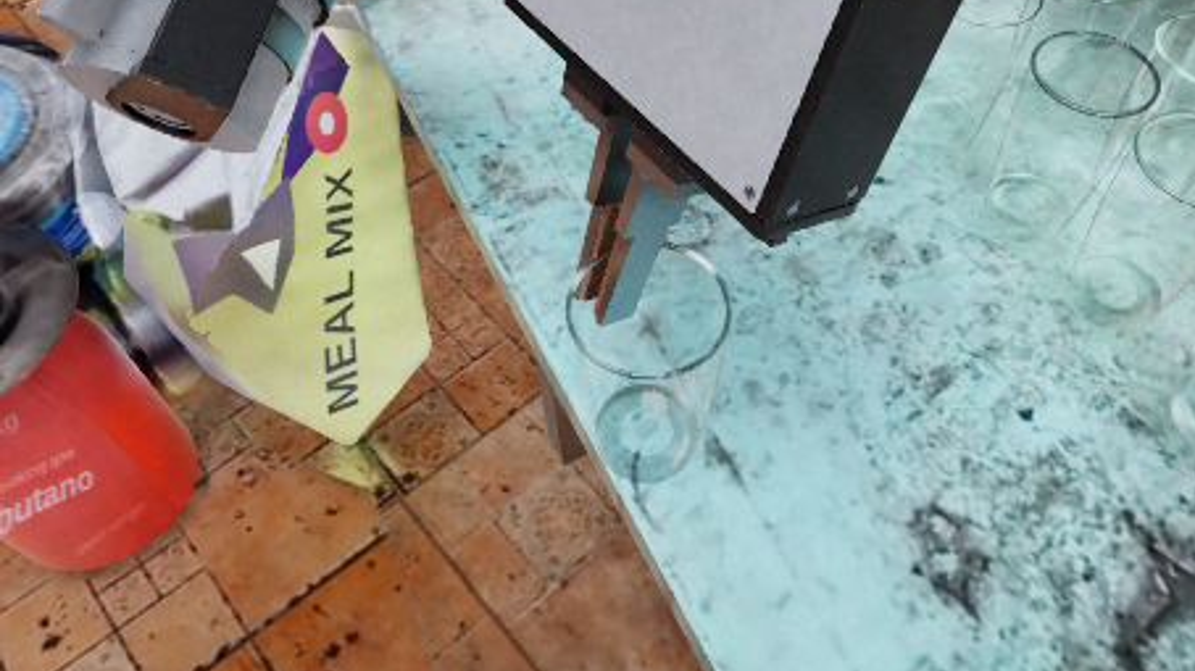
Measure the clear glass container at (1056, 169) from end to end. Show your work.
Actual size ~ 11.5 cm
Edge pixels: (995, 227), (1118, 39)
Size in pixels = sqrt((1118 - 995)**2 + (227 - 39)**2) = 225 px
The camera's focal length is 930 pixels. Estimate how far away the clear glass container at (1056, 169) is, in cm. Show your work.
Depth = focal length * actual size / size in pixels = 930 * 11.5 / 225 = 47.5 cm
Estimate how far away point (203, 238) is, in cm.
73.6
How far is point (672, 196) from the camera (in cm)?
29.0
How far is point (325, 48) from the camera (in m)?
0.699
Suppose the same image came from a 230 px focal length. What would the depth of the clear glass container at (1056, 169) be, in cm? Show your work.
Depth = focal length * actual size / size in pixels = 230 * 11.5 / 225 = 11.8 cm
